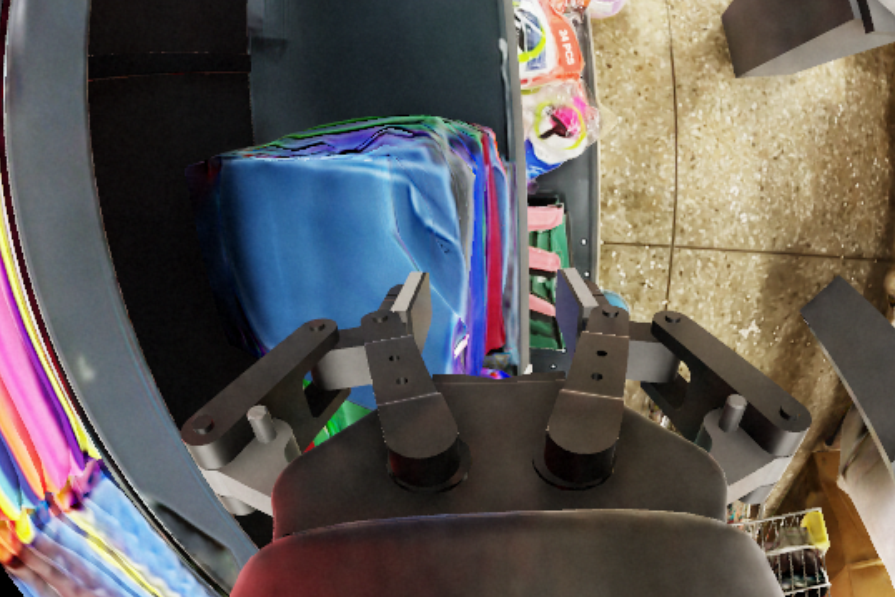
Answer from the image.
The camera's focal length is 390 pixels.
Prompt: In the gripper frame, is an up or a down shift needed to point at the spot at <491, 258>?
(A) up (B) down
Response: B

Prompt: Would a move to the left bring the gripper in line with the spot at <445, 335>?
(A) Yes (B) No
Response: A

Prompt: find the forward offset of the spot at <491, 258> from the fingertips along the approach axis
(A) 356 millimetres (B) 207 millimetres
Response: B

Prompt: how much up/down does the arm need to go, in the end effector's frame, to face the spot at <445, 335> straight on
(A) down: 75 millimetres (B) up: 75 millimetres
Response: A

